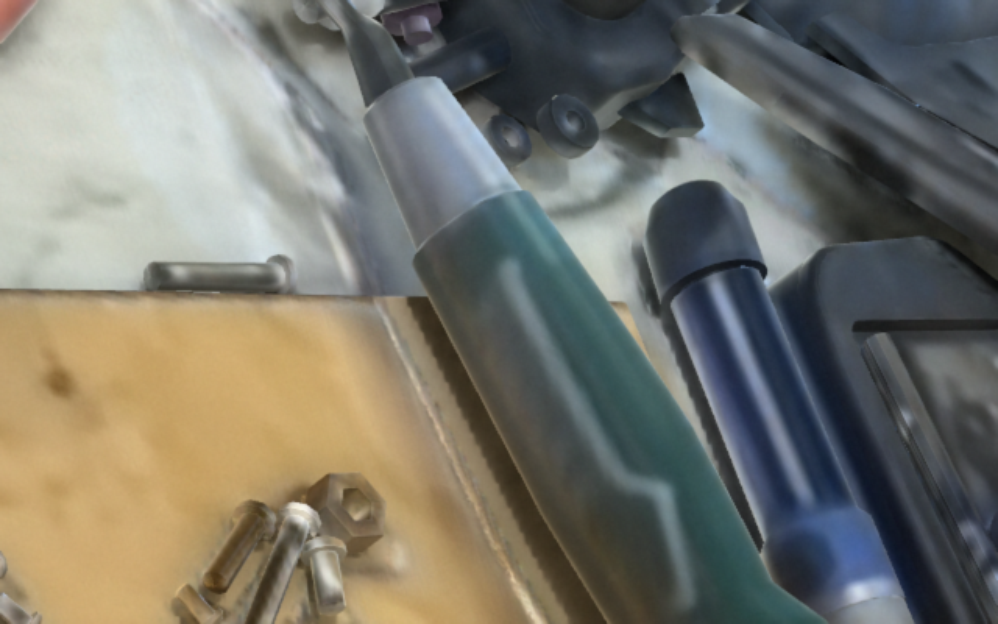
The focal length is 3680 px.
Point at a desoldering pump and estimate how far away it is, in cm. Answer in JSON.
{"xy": [830, 568], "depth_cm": 58.3}
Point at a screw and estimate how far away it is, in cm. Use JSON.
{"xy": [264, 521], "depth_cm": 51.2}
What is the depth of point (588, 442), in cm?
53.7
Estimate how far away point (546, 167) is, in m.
0.616
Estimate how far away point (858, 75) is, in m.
0.639
